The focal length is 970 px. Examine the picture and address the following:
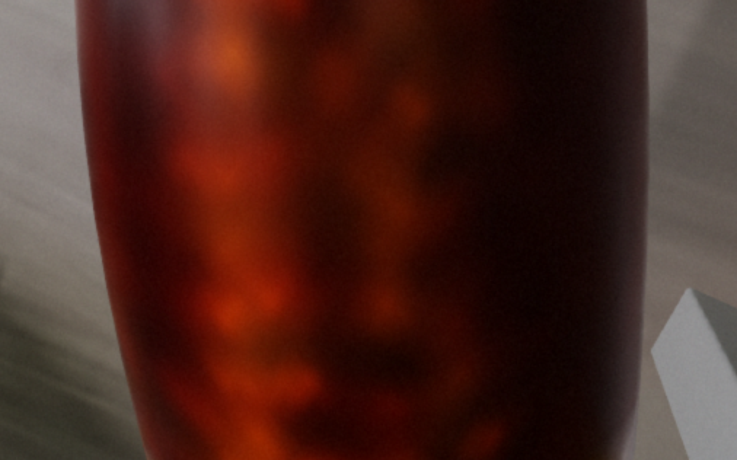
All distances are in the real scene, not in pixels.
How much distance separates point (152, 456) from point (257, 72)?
3.0 centimetres

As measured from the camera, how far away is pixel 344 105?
0.168 ft

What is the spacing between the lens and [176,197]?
0.056 meters

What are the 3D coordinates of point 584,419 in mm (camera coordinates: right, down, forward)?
(14, 12, 61)

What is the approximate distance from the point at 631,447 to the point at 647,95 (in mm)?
25

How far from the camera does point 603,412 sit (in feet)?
0.204

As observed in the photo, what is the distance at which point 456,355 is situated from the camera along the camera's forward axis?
55 mm

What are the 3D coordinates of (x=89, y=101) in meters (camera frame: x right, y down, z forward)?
(-0.017, -0.008, 0.061)

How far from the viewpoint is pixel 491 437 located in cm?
5.7

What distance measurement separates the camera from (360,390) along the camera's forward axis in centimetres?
5.5

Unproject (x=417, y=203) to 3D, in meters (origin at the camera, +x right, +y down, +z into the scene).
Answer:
(0.003, -0.001, 0.052)

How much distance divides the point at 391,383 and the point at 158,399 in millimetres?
17

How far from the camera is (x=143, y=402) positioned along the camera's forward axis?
2.57 inches

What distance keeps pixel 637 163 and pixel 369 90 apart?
0.021 meters

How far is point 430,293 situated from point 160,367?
19 millimetres

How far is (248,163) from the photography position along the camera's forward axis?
53 mm

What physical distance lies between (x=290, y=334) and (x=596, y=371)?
2.0cm

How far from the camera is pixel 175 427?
0.062 m
